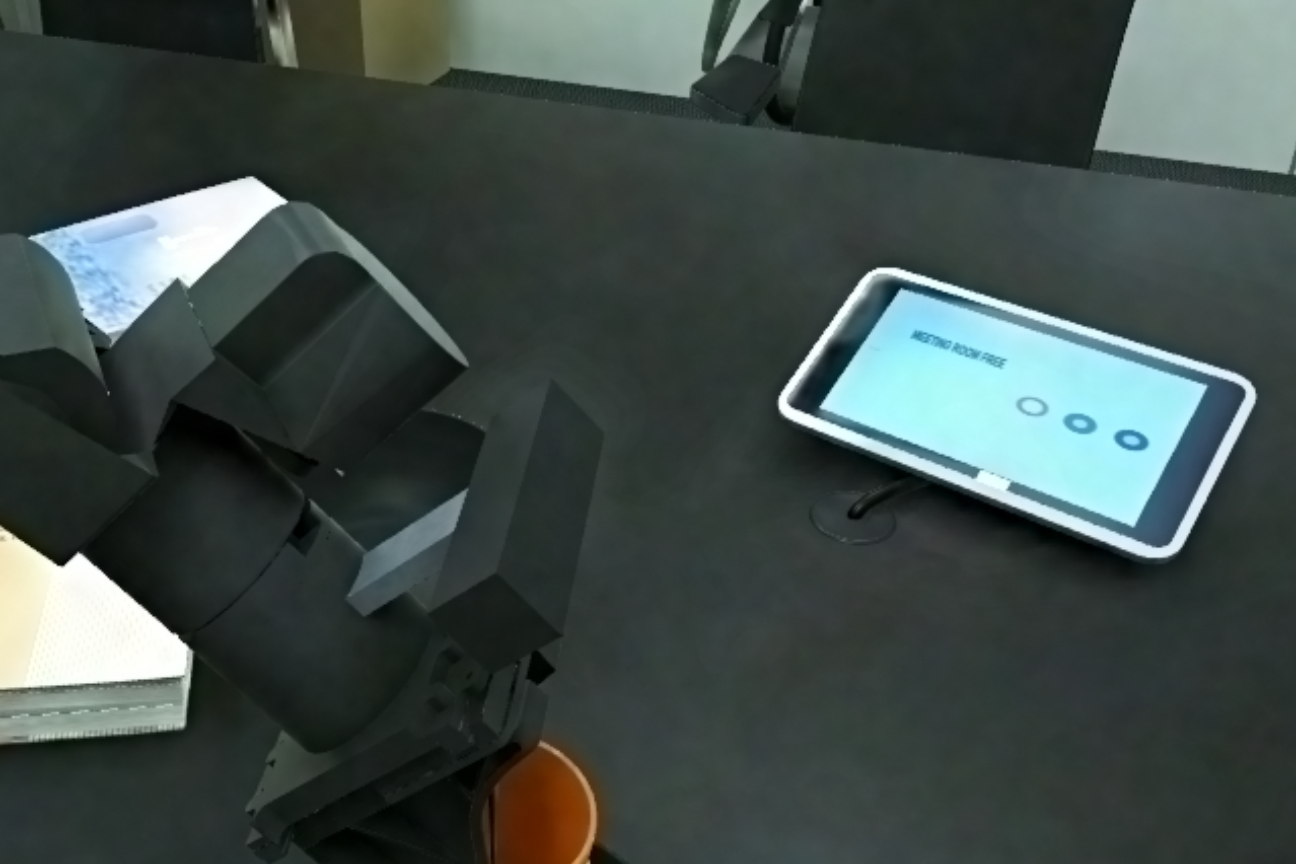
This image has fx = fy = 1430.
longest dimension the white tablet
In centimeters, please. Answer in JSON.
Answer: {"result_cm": 27}
